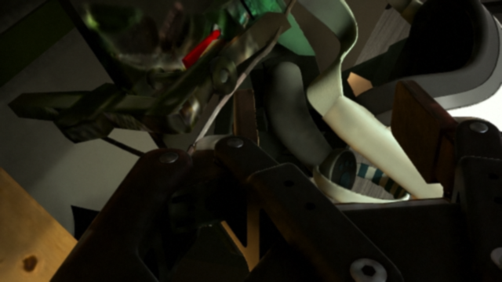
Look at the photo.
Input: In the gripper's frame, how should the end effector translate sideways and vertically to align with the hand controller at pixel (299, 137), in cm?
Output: 2.8 centimetres right, 13.1 centimetres down
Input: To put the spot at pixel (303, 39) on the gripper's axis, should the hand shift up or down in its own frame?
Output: down
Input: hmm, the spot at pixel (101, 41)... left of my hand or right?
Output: left
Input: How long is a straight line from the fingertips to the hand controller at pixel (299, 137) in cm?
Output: 24.4 centimetres
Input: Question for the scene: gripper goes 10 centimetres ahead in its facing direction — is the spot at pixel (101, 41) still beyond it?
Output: yep
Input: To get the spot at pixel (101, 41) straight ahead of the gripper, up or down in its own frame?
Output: down
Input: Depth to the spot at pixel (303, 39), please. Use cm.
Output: 44.7 centimetres
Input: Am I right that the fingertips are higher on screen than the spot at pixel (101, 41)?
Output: nope
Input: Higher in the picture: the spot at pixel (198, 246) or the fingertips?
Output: the fingertips
